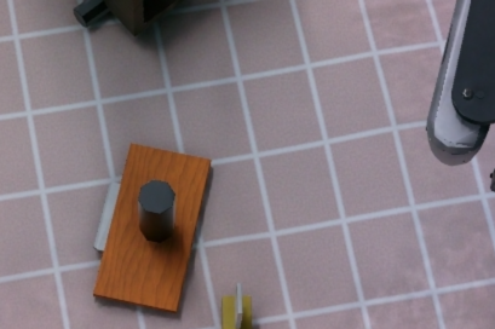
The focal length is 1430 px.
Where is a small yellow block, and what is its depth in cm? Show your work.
Pixel: (242, 312)
Opposite edges: (221, 314), (251, 314)
Apparent size = 251 - 221 = 30 px
Physical size: about 1.5 cm
Distance from the camera = focal length * physical size / apparent size = 1430 * 1.5 / 30 = 71.5 cm
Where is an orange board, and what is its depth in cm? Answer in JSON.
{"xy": [159, 196], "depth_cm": 73.0}
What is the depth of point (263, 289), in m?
0.768
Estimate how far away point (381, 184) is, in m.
0.789
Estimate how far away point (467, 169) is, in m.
0.792
